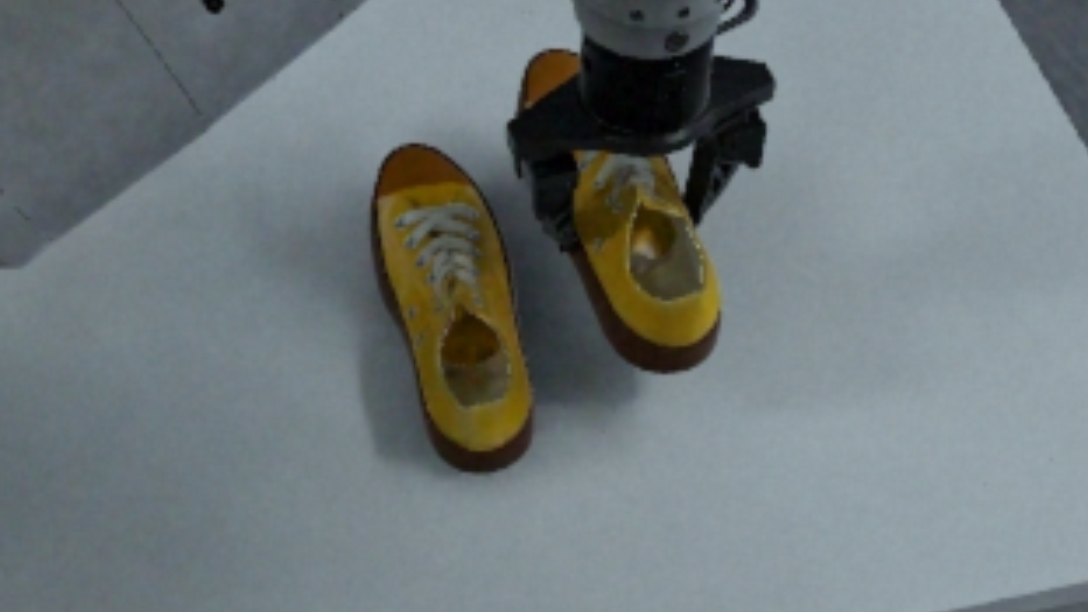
- the yellow sneaker located at (428, 288) - width (m): 0.076
